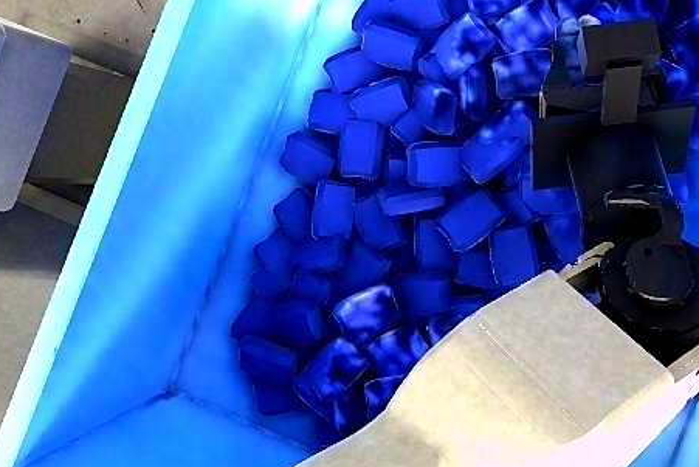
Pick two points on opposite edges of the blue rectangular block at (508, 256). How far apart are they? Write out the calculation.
Real size ≈ 3.4 cm
Opposite edges: (491, 260), (536, 251)
Size in the image = √((536 - 491)² + (260 - 251)²) = 46 px
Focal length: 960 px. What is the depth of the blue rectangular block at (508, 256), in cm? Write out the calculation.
Distance = focal length · real size / size in the image = 960 · 3.4 / 46 = 71.0 cm
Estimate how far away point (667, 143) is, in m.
0.619
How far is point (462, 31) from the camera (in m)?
0.729
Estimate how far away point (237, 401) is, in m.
0.781
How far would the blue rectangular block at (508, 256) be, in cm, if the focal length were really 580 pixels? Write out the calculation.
Distance = focal length · real size / size in the image = 580 · 3.4 / 46 = 42.9 cm
